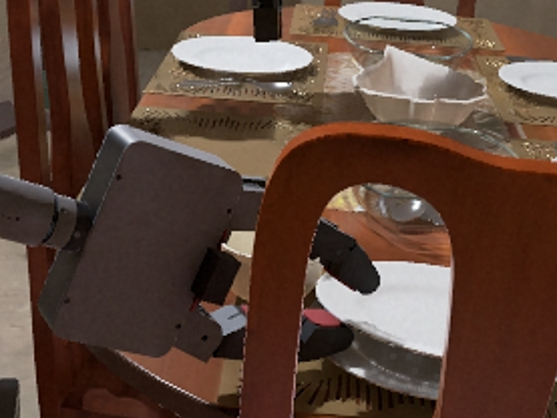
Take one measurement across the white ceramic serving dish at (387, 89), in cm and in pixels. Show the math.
Actual span ≈ 19.8 cm
Edges: (360, 73), (470, 114)
Span in the image = √((470 - 360)² + (114 - 73)²) = 117 px
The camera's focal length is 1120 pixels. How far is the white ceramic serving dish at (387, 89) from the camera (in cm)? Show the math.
Depth = focal length · actual span / span in the image = 1120 · 19.8 / 117 = 189.5 cm
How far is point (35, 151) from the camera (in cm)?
141.2
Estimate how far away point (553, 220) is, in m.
0.770
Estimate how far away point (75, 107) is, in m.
1.575
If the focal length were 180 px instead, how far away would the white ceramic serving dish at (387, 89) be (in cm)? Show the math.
Depth = focal length · actual span / span in the image = 180 · 19.8 / 117 = 30.5 cm
